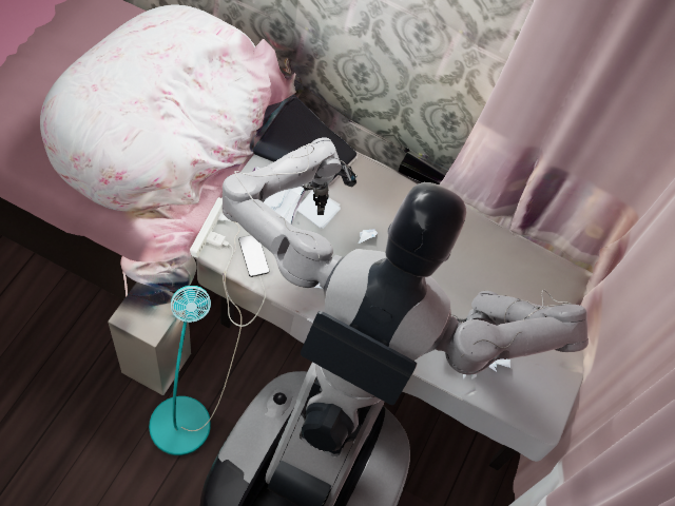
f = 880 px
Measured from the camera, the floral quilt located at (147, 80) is 2.75 meters away.
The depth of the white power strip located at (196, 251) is 2.84 meters.
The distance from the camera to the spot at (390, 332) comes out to 2.15 meters.
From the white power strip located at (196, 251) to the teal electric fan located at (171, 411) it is 0.80 meters.
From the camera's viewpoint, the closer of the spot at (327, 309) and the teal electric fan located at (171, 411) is the spot at (327, 309).
